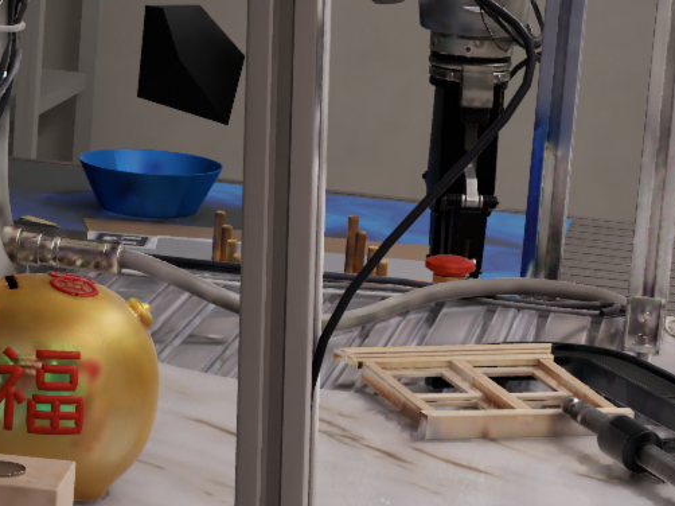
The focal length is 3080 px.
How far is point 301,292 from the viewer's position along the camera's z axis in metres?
1.340

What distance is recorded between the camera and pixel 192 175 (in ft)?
10.233

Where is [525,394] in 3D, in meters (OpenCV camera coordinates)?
(0.124, 0.093, 2.028)

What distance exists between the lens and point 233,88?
53.13 inches

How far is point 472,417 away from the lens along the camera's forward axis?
1.946 m

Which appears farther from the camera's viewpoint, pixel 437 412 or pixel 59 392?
pixel 437 412

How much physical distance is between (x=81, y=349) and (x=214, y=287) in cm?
44.7

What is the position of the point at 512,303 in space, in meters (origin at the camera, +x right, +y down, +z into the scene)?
(0.134, 0.039, 2.356)

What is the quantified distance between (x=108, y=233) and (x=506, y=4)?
1.978 ft

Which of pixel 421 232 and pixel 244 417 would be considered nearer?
pixel 244 417

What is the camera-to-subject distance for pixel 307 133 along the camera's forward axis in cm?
132.7

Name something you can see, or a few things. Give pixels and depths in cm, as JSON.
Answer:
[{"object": "blue bowl", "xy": [118, 179], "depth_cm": 311.4}, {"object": "golden piggy bank", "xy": [67, 401], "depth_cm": 169.6}]

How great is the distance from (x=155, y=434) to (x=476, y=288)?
50.7cm

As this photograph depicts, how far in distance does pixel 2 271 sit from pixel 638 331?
0.476 m

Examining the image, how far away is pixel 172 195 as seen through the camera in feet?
10.251

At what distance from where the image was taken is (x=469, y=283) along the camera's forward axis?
7.702 ft

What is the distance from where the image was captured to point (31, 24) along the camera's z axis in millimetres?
4544

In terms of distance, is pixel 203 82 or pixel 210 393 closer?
pixel 203 82
